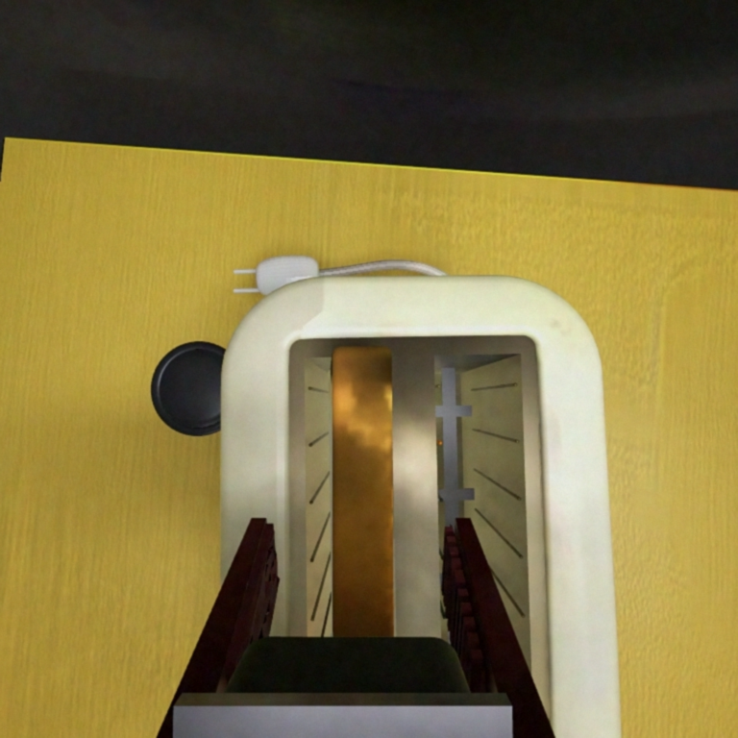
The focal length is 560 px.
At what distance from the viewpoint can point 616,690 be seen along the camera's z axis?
0.574 feet

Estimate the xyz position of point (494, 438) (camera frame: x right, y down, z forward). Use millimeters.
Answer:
(51, 28, 224)

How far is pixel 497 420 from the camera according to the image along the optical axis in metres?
0.219

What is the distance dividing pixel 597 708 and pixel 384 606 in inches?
3.18

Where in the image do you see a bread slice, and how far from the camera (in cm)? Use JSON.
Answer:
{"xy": [356, 539], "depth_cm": 15.3}

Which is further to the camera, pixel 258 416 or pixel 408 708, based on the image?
pixel 258 416

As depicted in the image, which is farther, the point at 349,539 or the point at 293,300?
the point at 293,300

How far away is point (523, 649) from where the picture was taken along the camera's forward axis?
0.186 metres

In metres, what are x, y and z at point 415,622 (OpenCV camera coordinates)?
(0.015, 0.081, 0.177)

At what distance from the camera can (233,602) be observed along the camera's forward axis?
11.4 centimetres

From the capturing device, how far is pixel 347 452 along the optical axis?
15.4cm

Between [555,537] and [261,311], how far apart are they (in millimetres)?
119

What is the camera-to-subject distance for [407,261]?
0.345 meters

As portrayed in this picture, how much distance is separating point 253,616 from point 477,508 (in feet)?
0.555

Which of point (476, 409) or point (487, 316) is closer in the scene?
point (487, 316)

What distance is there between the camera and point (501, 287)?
182 mm

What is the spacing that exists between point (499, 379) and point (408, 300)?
5.6 centimetres

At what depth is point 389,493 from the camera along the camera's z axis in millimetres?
154
